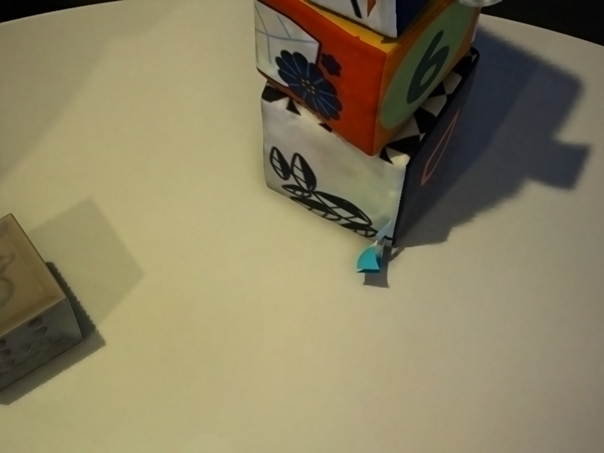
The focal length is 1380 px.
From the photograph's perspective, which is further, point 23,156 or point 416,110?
point 23,156

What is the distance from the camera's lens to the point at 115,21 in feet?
2.528

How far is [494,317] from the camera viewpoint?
690mm

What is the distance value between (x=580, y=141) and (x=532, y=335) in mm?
117

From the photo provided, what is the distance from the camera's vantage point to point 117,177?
0.725m

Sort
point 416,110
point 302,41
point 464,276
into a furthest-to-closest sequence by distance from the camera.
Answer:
point 464,276
point 416,110
point 302,41

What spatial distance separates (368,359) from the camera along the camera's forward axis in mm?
679

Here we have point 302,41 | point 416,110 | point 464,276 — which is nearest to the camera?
point 302,41

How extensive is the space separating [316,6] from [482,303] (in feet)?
0.623

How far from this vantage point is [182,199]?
71.9 centimetres

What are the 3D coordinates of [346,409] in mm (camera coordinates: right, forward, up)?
(21, 667, -88)

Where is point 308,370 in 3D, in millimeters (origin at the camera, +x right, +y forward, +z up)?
(3, 676, -71)

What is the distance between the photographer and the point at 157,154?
2.400 ft

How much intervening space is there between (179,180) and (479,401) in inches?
7.60

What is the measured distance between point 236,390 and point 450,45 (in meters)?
0.195

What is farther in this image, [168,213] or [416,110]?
[168,213]

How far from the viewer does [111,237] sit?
709mm

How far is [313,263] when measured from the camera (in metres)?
0.703

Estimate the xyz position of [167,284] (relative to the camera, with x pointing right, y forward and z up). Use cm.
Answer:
(-6.8, 69.7, -2.9)

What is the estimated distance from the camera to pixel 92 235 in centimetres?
70.9

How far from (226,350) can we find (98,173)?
122 millimetres

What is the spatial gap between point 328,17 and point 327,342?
0.177m

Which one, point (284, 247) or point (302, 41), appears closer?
point (302, 41)
